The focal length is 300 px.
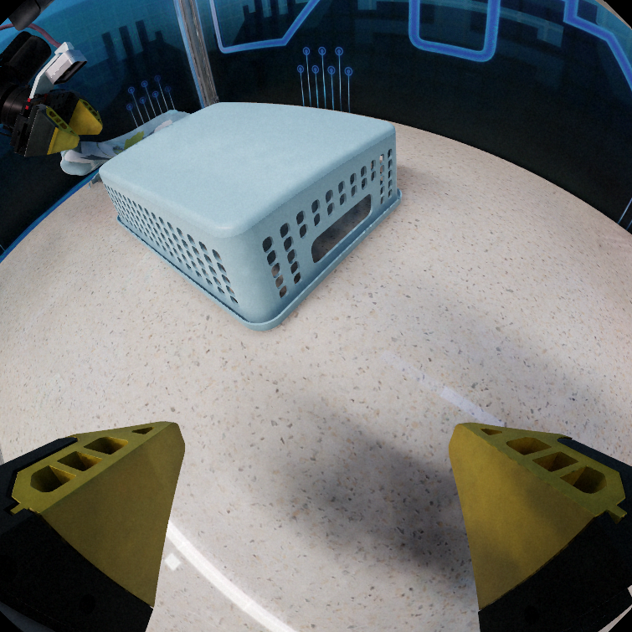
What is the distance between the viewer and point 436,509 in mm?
131

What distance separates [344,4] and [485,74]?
0.829ft

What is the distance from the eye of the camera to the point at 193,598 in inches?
4.12

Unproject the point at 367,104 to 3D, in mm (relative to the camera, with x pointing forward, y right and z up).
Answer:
(428, 91, 376)

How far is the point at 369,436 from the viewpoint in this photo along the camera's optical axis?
0.523ft

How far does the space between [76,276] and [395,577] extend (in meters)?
0.405

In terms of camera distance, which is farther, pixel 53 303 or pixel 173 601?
pixel 53 303

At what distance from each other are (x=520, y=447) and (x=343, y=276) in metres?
0.180

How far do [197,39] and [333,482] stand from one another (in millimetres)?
879

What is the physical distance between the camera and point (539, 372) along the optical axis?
6.59 inches

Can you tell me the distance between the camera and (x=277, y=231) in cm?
16.8

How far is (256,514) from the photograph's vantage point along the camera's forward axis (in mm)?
137

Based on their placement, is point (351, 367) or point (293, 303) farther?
point (293, 303)

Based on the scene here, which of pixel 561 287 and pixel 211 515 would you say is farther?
pixel 561 287

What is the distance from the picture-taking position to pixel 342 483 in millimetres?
145

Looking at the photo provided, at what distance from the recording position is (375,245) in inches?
9.66

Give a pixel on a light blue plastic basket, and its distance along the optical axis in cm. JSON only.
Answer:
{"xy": [181, 177], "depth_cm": 18.6}

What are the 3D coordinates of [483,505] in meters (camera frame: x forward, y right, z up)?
(0.063, 0.048, -0.054)
